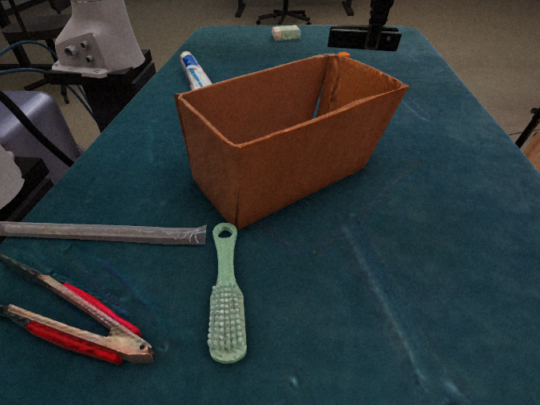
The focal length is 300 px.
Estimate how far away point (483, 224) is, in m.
0.371
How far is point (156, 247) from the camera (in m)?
0.367
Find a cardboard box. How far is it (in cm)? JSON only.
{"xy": [239, 165], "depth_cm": 29.5}
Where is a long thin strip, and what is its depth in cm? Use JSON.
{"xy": [61, 229], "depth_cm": 37.9}
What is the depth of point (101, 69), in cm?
71.2
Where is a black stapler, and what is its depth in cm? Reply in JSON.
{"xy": [347, 41], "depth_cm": 54.5}
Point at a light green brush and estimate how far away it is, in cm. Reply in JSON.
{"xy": [227, 347], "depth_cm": 26.6}
